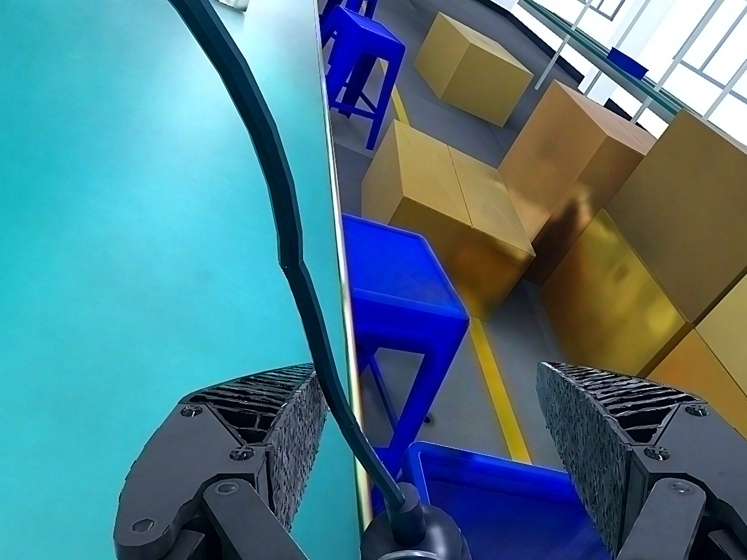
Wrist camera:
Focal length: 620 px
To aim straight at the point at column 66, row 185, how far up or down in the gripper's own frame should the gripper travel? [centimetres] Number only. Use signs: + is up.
4.1
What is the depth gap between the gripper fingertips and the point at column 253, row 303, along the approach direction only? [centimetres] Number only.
19.2
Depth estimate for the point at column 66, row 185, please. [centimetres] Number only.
38.8
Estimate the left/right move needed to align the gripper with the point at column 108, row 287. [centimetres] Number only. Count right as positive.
-17.2
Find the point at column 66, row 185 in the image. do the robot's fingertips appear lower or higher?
lower
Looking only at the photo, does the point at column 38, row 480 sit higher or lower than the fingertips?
lower
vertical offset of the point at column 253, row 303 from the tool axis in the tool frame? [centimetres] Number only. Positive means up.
-3.0
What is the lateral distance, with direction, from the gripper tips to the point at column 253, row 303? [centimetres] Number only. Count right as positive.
-10.5
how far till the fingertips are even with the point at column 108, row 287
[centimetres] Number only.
14.6
